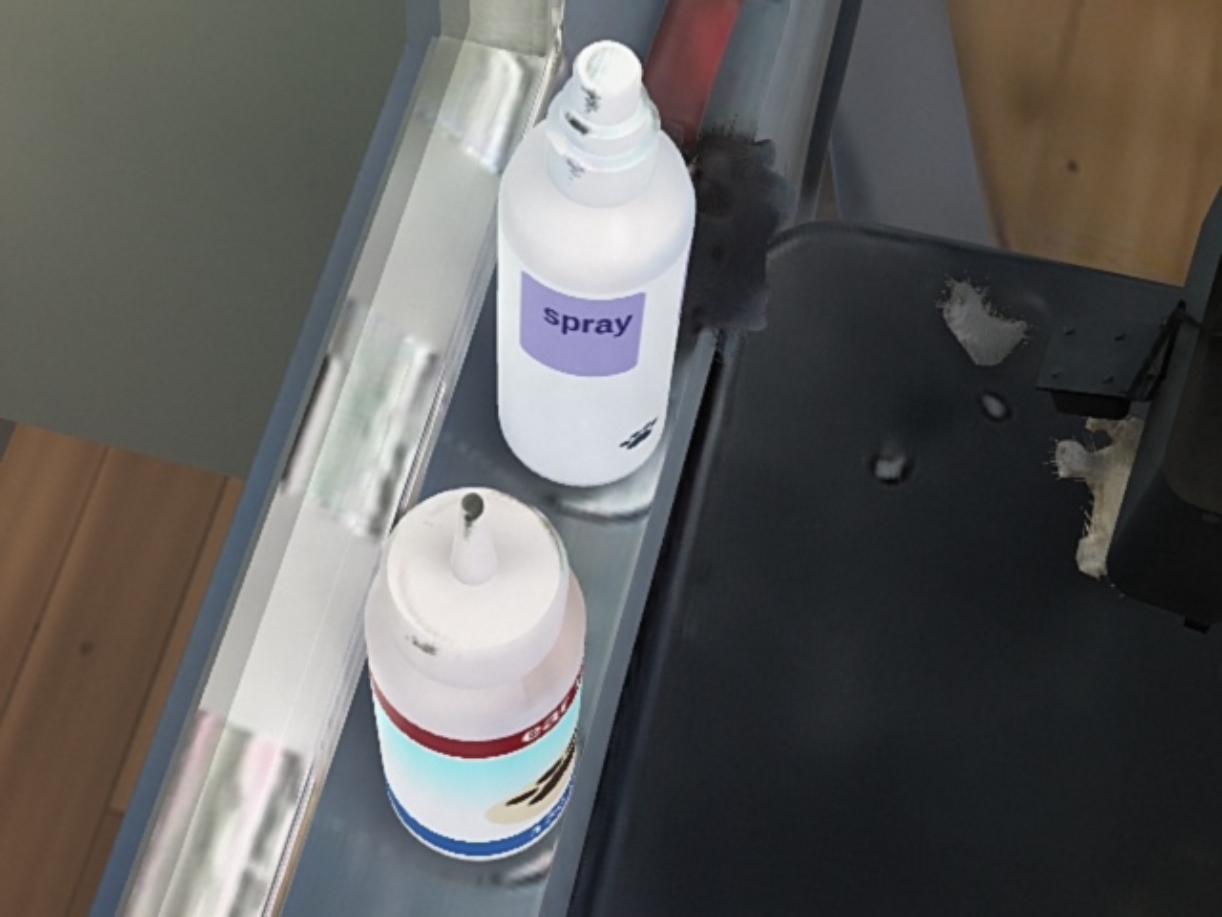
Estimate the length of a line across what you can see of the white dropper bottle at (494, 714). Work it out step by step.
Real span ≈ 4.8 cm
Endpoints: (376, 718), (578, 712)
Apparent span = √((578 - 376)² + (718 - 712)²) = 202 px
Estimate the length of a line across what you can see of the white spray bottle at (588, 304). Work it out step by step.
Real span ≈ 4.7 cm
Endpoints: (498, 296), (679, 314)
Apparent span = √((679 - 498)² + (314 - 296)²) = 182 px
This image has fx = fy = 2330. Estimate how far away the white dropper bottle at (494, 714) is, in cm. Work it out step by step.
Depth = focal length × real span / apparent span = 2330 × 4.8 / 202 = 55.4 cm
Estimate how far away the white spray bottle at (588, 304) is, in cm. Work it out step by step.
Depth = focal length × real span / apparent span = 2330 × 4.7 / 182 = 60.2 cm
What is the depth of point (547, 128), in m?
0.542
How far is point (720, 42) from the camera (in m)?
0.729
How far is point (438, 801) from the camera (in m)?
0.580
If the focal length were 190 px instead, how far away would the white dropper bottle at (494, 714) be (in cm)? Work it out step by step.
Depth = focal length × real span / apparent span = 190 × 4.8 / 202 = 4.5 cm
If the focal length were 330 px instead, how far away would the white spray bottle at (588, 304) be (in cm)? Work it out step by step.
Depth = focal length × real span / apparent span = 330 × 4.7 / 182 = 8.5 cm
